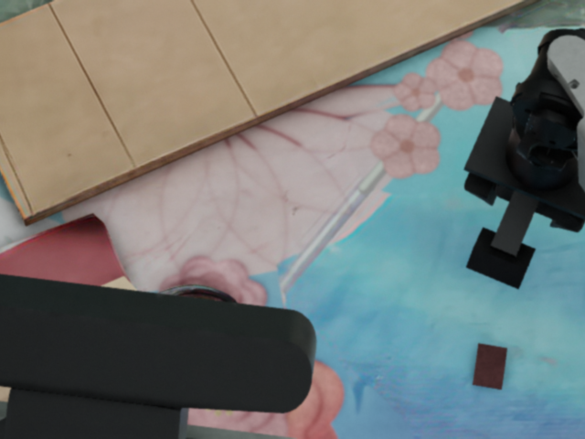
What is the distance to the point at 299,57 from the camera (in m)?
1.582

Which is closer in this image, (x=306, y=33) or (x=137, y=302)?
(x=137, y=302)

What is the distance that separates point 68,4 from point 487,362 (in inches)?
18.84

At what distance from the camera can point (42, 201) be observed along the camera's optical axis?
60.08 inches

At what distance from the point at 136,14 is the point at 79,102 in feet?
0.320

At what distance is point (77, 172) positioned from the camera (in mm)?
1537

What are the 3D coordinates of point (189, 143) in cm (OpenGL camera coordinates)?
(-8.7, 6.5, -154.9)

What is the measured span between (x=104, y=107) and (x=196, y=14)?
0.119 metres

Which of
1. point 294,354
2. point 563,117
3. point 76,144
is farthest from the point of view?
point 76,144

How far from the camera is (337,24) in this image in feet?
5.234

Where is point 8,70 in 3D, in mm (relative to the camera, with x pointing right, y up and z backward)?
(-244, 128, -1571)

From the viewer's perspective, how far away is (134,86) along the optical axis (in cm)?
156.8

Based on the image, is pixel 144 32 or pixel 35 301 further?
pixel 144 32

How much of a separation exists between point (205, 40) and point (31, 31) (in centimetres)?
15.1

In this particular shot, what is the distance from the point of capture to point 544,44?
1.274m

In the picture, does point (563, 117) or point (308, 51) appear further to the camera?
point (308, 51)

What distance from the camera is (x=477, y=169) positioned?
138.0 cm

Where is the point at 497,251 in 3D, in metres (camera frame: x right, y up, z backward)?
(0.150, -0.024, -1.343)

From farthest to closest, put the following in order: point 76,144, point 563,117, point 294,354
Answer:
point 76,144
point 563,117
point 294,354

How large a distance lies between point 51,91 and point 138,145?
9.1cm

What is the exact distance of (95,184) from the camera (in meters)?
1.533

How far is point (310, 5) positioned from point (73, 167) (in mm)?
254

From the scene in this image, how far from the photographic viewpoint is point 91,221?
151.8 centimetres
